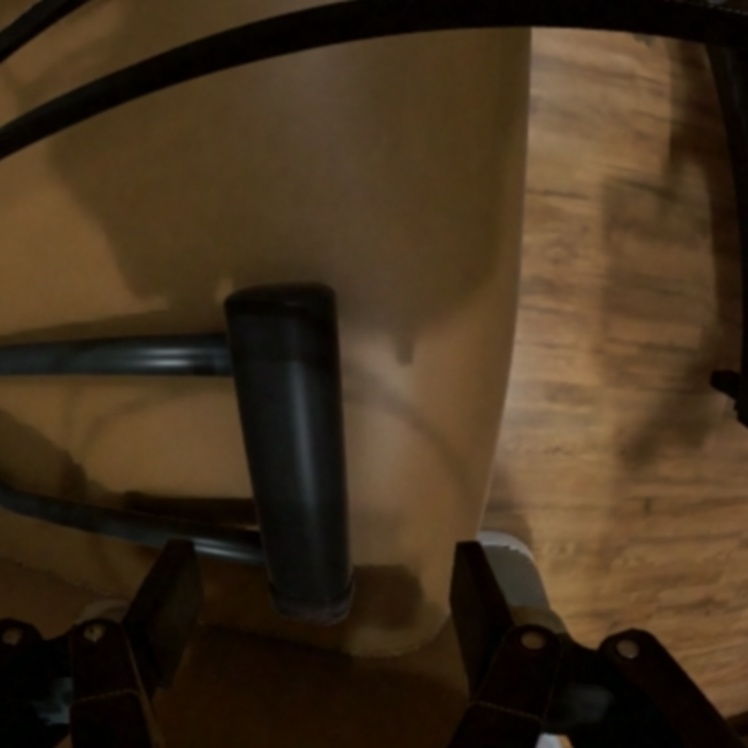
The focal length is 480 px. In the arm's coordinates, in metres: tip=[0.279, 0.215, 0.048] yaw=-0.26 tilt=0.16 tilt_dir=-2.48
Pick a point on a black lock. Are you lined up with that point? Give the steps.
Black lock: pixel (273, 321)
Going straight down, the gripper lands at: (350, 431)
Error right in the picture ≈ -0.022 m
Error up in the picture ≈ 0.056 m
Picture right, in the arm's axes = (cos(yaw), sin(yaw)) = (cos(-0.26), sin(-0.26)) = (0.966, -0.257)
Picture up, in the arm's axes = (-sin(yaw), cos(yaw)) = (0.257, 0.966)
Move = error right × picture right + error up × picture up = -0.022 × (0.966, -0.257) + 0.056 × (0.257, 0.966) = (-0.007, 0.060) m
Goal = tip + move = (0.279, 0.215) + (-0.007, 0.060) = (0.272, 0.275) m
Length of the move = √((-0.007)² + 0.060²) = 0.060 m
Lined up (within 0.02 m)? 0.060 ≥ 0.02, so no
